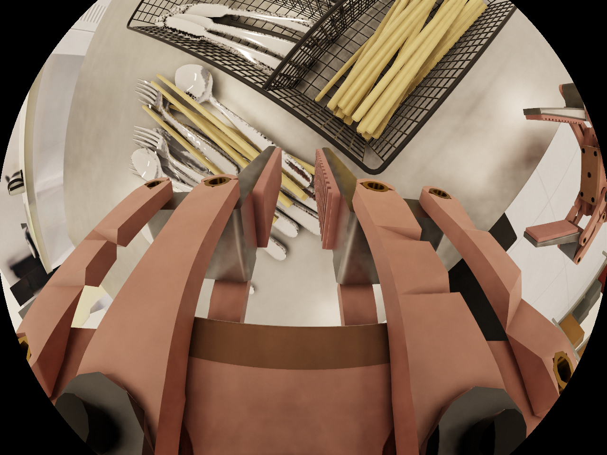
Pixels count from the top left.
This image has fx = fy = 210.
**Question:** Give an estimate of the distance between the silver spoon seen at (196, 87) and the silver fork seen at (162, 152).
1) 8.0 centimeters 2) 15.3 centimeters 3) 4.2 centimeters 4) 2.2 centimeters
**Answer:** 1)

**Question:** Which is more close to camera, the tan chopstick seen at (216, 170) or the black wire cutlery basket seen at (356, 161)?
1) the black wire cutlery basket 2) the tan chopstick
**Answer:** 1)

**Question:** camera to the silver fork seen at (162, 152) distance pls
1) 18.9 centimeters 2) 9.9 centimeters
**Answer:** 1)

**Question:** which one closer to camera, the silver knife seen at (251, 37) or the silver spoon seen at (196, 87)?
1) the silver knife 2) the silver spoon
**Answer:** 1)

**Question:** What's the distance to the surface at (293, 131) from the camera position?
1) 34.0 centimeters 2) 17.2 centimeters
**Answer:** 2)

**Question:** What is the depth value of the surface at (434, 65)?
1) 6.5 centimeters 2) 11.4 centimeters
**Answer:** 2)

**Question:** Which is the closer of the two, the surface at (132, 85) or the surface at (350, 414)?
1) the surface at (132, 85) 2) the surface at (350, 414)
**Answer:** 2)

